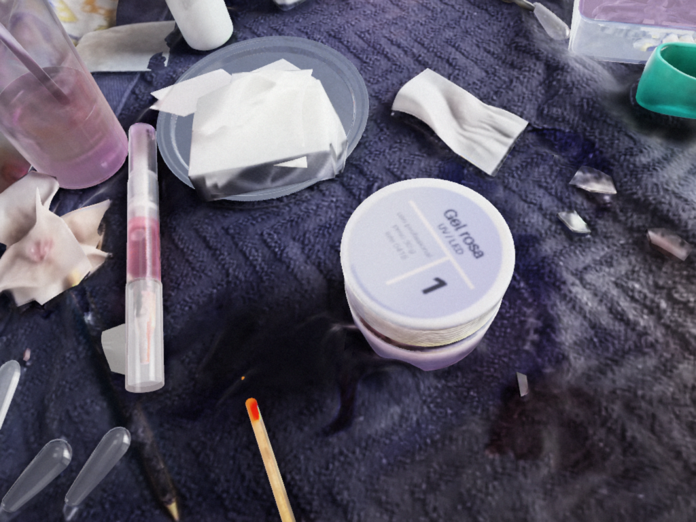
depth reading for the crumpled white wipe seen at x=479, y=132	21.4 cm
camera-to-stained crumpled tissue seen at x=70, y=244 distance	18.8 cm
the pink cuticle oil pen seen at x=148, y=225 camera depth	19.5 cm
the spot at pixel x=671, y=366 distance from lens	16.6 cm
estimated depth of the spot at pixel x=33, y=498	16.3 cm
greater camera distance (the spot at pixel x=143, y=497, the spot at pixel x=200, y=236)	the spot at pixel x=200, y=236
